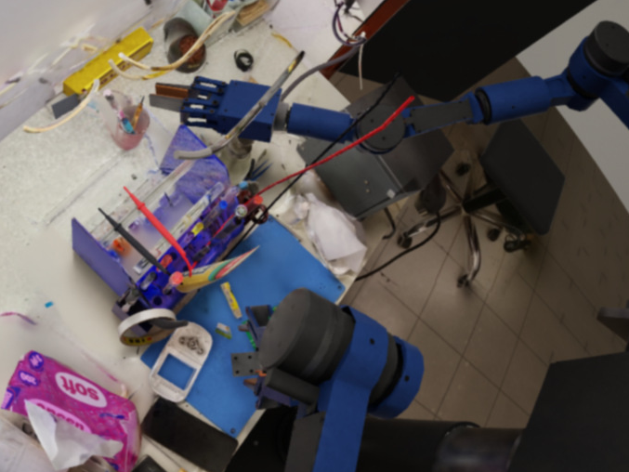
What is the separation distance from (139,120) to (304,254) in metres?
0.379

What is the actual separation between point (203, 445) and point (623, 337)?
69.3 centimetres

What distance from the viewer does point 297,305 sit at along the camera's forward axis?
30.9 cm

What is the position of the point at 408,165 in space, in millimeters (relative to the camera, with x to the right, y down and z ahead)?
(166, -124, 823)

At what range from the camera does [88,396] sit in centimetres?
59.9

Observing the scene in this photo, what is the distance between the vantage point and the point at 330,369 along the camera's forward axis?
29.8 centimetres

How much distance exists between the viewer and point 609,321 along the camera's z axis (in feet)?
1.990

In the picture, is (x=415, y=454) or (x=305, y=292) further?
(x=415, y=454)

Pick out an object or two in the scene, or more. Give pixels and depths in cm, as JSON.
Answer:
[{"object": "white plastic box", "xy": [8, 455], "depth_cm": 52.7}, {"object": "tape roll", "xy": [164, 312], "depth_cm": 62.9}, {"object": "pink tissue pack", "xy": [43, 390], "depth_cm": 53.9}, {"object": "black smartphone", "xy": [194, 433], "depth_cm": 68.8}, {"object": "cable", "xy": [249, 116], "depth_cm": 53.7}]

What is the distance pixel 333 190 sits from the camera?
0.916 m

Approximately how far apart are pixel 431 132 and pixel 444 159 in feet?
0.190

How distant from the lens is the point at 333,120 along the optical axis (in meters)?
0.673

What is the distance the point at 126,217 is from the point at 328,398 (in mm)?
423

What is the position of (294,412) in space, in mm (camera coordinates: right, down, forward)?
(-54, 475, 1226)

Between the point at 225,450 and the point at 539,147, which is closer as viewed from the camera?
the point at 225,450

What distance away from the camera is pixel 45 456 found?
0.552 metres

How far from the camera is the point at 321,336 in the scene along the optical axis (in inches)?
11.49

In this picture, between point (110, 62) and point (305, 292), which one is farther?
point (110, 62)
